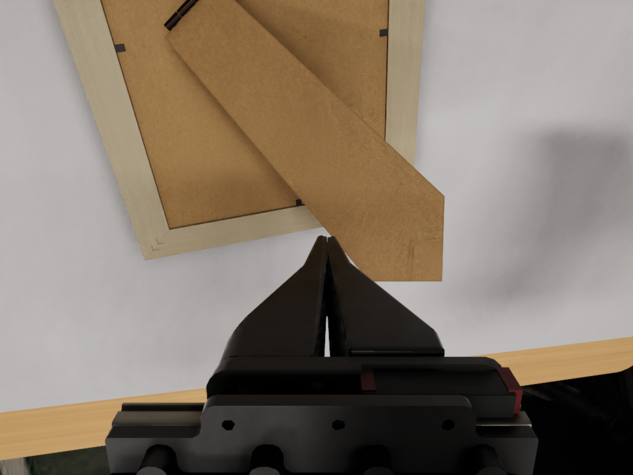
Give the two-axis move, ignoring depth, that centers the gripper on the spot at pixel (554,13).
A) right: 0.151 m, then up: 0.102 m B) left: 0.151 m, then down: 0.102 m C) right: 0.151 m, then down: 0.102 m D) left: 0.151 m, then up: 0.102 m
A) right: 0.151 m, then up: 0.102 m
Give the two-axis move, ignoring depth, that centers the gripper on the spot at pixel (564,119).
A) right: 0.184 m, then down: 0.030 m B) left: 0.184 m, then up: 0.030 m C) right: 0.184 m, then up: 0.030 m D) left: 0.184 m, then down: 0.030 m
C) right: 0.184 m, then up: 0.030 m
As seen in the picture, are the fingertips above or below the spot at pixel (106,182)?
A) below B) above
A) below
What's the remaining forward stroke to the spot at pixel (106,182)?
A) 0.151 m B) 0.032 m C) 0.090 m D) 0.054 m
A) 0.151 m
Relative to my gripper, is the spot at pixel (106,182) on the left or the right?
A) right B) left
B) left
